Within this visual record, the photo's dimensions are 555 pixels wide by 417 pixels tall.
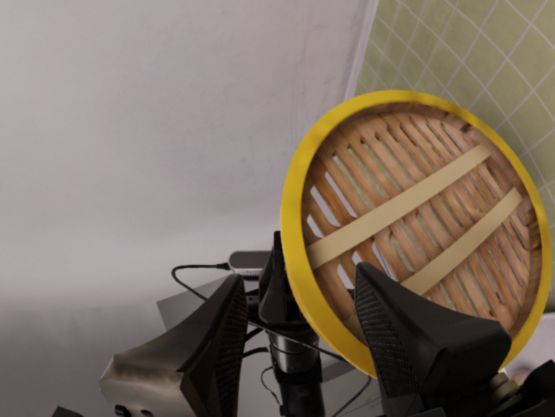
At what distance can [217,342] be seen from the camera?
0.070 meters

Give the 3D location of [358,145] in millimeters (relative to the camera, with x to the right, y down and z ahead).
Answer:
(61, -48, 199)

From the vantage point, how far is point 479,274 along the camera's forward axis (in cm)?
15.8

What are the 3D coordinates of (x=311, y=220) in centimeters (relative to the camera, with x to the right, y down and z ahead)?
(18.4, 6.4, 146.7)

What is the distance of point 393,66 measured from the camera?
34.1 cm

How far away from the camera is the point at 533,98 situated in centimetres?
15.5

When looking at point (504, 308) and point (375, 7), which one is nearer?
point (504, 308)

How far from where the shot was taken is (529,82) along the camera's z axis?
152 millimetres

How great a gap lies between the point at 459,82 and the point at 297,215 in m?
0.257

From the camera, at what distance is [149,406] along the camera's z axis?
45 millimetres

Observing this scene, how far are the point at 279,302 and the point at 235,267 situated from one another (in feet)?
0.360

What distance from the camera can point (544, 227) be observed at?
0.146 meters

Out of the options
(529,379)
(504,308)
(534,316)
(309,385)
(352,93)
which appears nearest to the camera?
(529,379)

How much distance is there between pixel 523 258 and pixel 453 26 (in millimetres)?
240

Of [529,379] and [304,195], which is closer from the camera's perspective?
[529,379]

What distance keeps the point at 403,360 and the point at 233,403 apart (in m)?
0.055

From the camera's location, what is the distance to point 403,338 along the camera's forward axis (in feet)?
0.207
